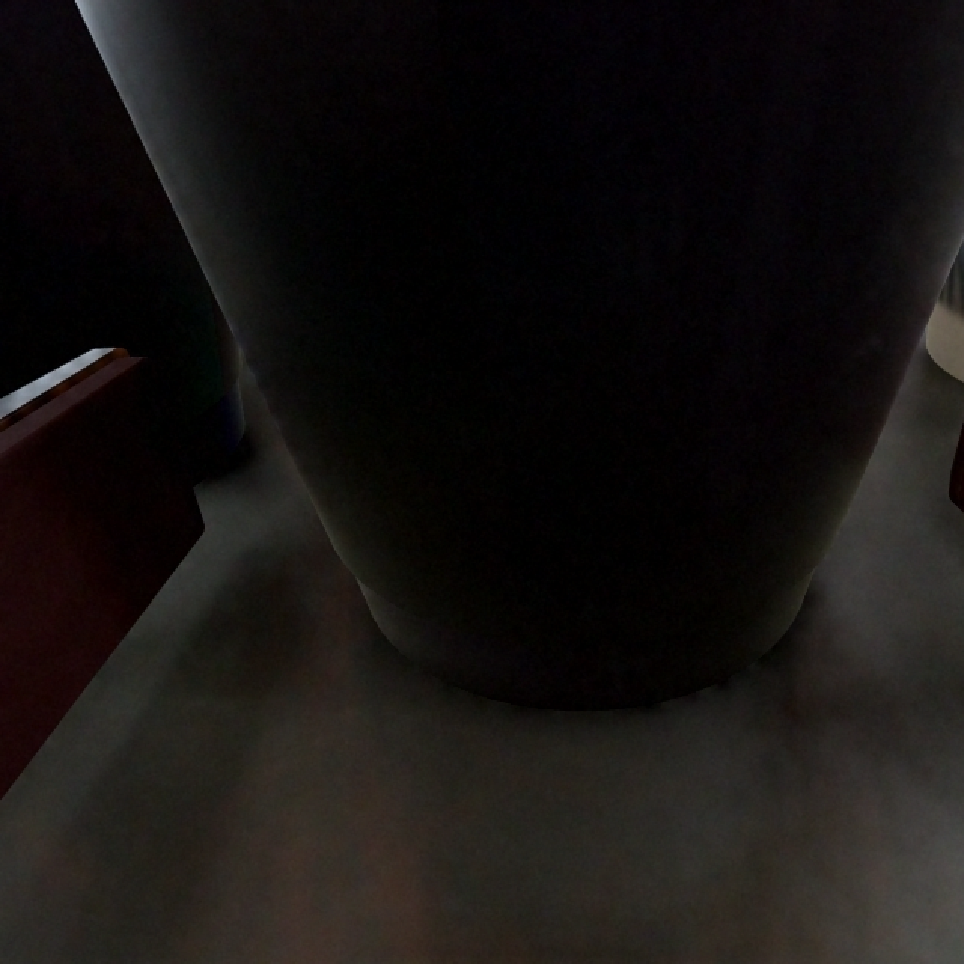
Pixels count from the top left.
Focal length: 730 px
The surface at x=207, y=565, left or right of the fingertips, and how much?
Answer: Should be 4.7 centimeters to the left.
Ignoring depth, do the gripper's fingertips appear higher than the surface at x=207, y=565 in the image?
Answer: Yes.
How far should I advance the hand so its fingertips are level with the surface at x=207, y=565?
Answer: I'd say 0.8 centimeters.
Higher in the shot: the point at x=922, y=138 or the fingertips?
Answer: The point at x=922, y=138 is higher in the shot.
